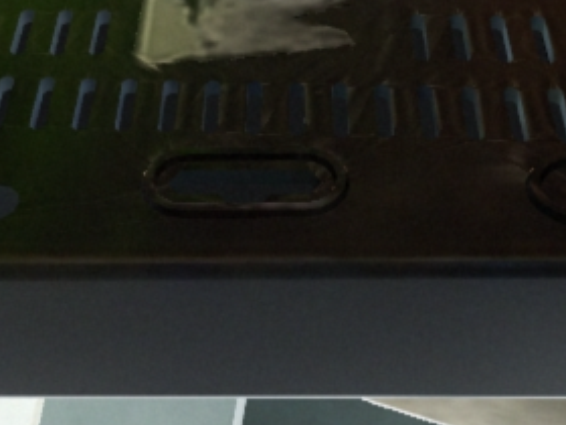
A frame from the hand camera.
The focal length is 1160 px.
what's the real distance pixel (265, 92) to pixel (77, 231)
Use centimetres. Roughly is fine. Around 3 cm.
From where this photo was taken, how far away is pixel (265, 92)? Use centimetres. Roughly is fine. 14 cm.
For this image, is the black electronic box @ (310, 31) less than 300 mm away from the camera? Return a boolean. True
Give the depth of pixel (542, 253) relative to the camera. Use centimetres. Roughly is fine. 12 cm.
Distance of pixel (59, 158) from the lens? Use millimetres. I'd say 136 mm.
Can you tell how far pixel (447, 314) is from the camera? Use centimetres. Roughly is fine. Around 13 cm.
